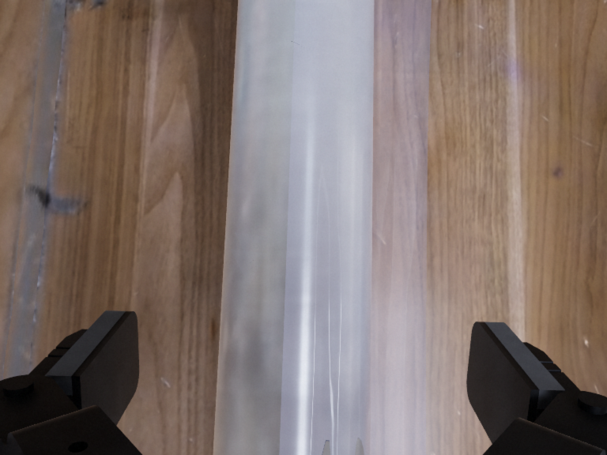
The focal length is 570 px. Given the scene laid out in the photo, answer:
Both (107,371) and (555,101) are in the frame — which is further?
(555,101)

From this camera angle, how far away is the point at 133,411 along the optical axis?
0.39 m

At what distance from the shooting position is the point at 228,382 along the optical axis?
151mm

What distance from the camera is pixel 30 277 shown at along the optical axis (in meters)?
0.41

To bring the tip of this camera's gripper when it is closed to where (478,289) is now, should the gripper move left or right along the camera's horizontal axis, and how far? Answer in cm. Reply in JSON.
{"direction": "right", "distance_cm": 12.7}

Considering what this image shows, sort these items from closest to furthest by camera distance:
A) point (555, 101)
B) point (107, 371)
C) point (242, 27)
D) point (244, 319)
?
1. point (107, 371)
2. point (244, 319)
3. point (242, 27)
4. point (555, 101)

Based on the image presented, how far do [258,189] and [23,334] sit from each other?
0.32 meters

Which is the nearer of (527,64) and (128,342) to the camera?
(128,342)

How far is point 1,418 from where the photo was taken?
0.297 feet

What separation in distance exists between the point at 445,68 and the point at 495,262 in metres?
0.16

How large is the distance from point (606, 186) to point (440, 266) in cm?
14.2

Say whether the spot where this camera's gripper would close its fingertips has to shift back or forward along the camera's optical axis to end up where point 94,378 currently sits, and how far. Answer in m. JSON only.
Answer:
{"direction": "back", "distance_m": 0.037}

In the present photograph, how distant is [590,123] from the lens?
1.432ft

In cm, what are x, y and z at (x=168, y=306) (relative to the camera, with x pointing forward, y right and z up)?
(40.6, -9.7, -5.7)

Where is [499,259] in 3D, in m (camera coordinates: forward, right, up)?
(0.416, 0.144, -0.024)

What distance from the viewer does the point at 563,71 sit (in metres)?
0.44

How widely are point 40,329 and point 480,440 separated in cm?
31.9

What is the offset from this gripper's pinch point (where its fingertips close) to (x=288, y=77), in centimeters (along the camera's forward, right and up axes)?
(0.7, -0.4, 7.2)

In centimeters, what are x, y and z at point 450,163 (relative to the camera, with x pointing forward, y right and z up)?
(42.9, 11.1, 4.8)

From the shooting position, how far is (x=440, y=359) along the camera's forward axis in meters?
0.40

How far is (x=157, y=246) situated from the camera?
414 mm

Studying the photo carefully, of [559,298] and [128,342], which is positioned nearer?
[128,342]

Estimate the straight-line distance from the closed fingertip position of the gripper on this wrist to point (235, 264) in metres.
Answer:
0.03

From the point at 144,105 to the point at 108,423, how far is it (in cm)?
38.4

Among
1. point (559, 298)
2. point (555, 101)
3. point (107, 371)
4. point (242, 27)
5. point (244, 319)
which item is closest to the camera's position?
point (107, 371)

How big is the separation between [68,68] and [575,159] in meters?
0.40

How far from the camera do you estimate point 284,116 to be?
0.16 metres
